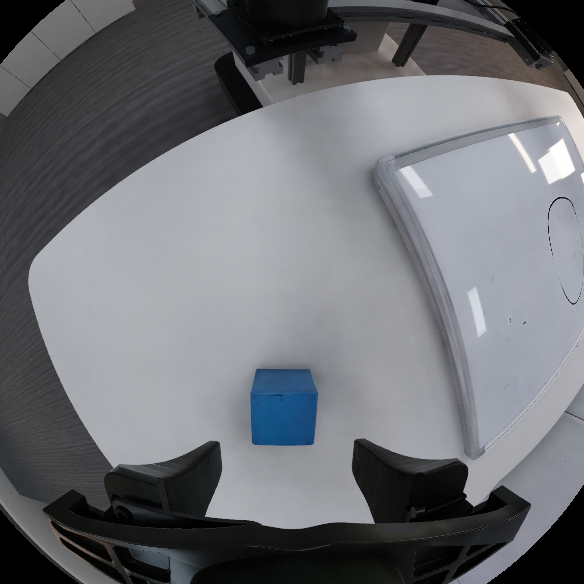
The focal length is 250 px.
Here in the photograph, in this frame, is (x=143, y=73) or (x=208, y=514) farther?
(x=143, y=73)

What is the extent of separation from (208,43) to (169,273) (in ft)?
5.36

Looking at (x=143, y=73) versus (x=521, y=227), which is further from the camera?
(x=143, y=73)

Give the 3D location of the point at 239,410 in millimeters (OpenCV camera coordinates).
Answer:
(-50, 115, 218)

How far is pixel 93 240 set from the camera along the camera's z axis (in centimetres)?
20.3

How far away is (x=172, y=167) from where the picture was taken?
20.3 cm

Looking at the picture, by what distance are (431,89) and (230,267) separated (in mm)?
335

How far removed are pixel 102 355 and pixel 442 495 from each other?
30.2cm

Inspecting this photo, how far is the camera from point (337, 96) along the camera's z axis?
20.5 cm

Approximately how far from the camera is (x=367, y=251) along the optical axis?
21.5 centimetres

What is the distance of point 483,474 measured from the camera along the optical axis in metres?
0.24

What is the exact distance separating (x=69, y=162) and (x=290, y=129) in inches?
61.50

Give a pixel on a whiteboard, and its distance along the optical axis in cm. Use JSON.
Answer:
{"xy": [516, 317], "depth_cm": 20.8}

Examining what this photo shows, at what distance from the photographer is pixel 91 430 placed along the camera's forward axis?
0.21 meters

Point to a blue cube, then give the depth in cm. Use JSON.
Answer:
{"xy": [274, 391], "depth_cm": 16.9}

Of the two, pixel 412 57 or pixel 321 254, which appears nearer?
pixel 321 254

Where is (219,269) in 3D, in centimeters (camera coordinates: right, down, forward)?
(-6.3, -2.0, 21.0)

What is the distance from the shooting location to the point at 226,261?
210mm

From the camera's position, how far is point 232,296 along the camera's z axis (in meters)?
0.21
